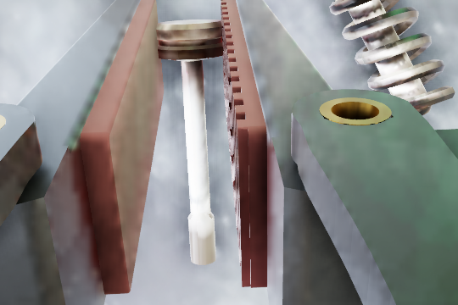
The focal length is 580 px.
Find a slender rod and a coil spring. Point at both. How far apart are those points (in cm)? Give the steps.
Slender rod: at (184, 41), depth ≈ 11.7 cm
Coil spring: at (410, 86), depth ≈ 13.0 cm
Offset in the image plane ≈ 5.0 cm
Depth offset = 13.0 - 11.7 = 1.3 cm
Straight-line distance = sqrt(offset in the image plane^2 + depth offset^2) = sqrt(5.0^2 + 1.3^2) = 5.2 cm
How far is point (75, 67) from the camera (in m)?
0.078
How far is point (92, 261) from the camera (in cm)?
6.3
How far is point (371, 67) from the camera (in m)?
0.143
